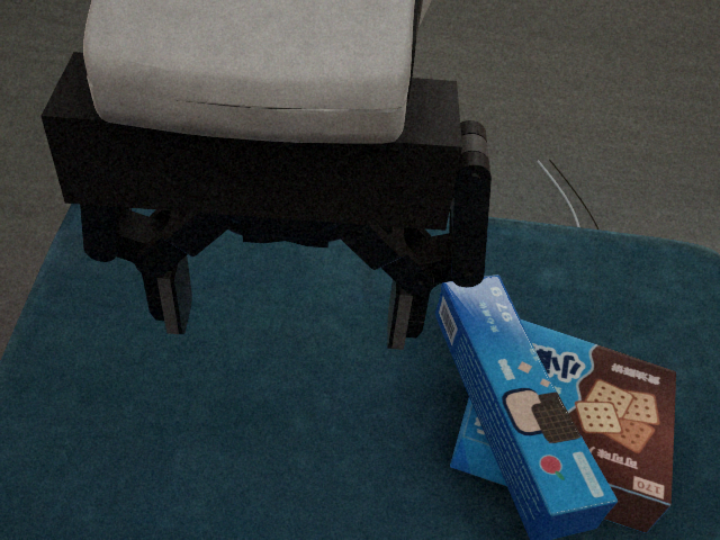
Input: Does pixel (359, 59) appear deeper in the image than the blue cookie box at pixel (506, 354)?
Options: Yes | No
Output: No
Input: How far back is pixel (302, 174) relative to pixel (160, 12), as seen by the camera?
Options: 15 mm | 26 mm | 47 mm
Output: 26 mm
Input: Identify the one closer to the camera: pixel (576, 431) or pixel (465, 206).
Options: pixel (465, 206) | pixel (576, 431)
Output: pixel (465, 206)
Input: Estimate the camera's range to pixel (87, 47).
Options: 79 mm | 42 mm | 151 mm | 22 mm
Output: 151 mm
